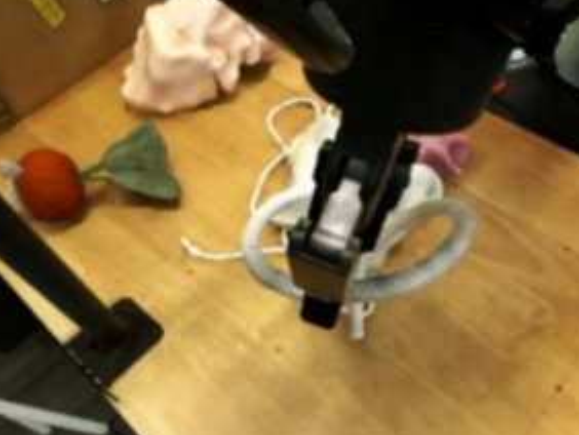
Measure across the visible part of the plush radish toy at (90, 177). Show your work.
Actual size ≈ 18.3 cm
Opposite edges: (11, 198), (167, 158)
Apparent size = √((167 − 11)² + (198 − 158)²) = 161 px
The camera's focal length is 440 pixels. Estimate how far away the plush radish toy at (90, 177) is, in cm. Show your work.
Depth = focal length × actual size / apparent size = 440 × 18.3 / 161 = 50.0 cm
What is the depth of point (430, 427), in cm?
40.2
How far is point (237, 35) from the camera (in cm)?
61.3
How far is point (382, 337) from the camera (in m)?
0.45
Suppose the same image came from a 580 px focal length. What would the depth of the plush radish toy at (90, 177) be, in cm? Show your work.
Depth = focal length × actual size / apparent size = 580 × 18.3 / 161 = 65.9 cm
